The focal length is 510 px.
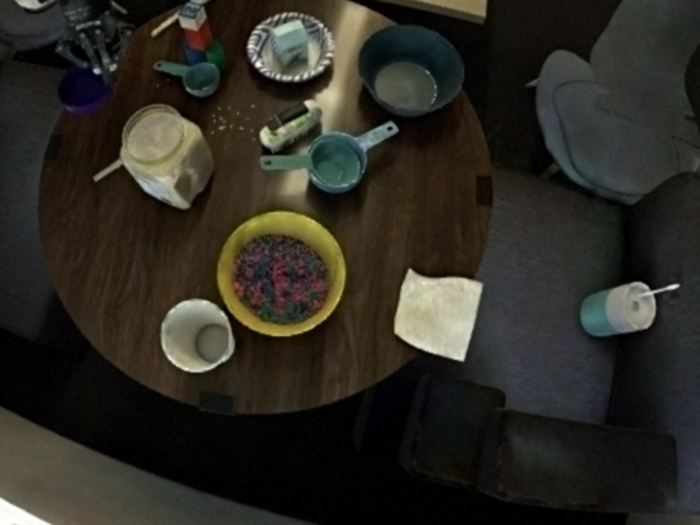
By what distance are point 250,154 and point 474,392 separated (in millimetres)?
789

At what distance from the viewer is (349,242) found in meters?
0.773

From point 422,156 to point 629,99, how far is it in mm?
1276

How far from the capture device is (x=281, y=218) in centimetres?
71.8

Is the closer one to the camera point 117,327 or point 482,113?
point 117,327

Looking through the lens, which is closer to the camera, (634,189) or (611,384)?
(611,384)

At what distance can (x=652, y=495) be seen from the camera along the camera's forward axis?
38.65 inches

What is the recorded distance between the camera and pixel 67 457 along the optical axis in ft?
4.276

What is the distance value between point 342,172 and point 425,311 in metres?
0.250

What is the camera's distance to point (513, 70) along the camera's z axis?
84.40 inches

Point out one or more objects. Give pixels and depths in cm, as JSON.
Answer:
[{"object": "cream sheet", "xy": [446, 304], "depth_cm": 75.4}, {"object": "white scrub brush", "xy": [272, 138], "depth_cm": 77.6}, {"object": "large beige jar", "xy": [159, 150], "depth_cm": 66.3}, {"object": "chair", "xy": [635, 136], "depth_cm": 159.6}, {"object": "patterned plate", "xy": [322, 35], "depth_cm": 82.9}, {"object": "blue bowl", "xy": [392, 59], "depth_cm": 85.0}]

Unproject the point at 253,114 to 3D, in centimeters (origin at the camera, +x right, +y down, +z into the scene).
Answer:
(-16.1, -24.5, 81.6)

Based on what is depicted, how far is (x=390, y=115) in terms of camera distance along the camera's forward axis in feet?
2.723

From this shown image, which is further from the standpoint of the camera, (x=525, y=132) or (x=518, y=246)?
(x=525, y=132)

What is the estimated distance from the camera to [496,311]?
1.433 m

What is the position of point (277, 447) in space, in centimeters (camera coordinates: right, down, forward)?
(-25.2, 64.8, 169.7)

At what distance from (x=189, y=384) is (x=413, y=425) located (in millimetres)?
699

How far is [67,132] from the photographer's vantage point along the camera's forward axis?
2.591 ft
